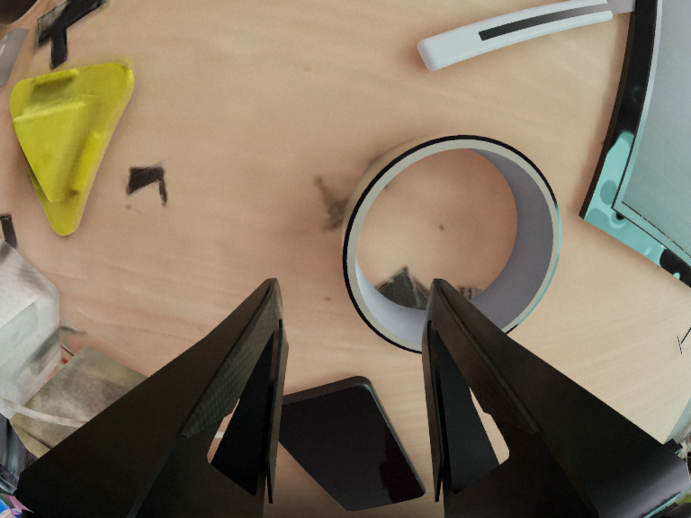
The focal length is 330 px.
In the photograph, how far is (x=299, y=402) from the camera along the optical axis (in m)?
0.163

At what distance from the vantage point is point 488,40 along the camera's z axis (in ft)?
0.326

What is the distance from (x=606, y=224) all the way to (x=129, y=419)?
0.192m

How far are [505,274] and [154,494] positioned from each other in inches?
5.94

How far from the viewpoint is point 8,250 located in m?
0.131

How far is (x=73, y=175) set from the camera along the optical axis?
114 mm

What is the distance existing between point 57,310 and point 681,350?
488mm

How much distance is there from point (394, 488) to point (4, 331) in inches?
10.67

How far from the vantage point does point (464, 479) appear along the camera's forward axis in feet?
0.219

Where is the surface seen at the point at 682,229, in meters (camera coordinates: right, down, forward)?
(0.212, -0.018, 0.127)

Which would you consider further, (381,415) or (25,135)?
(381,415)

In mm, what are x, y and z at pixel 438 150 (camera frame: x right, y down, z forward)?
(29, -34, 96)

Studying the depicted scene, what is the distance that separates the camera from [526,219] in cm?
12.6

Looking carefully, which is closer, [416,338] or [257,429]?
[257,429]

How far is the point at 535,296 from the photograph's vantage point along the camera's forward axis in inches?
4.55

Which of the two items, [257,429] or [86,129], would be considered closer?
[257,429]

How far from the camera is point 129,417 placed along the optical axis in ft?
0.121
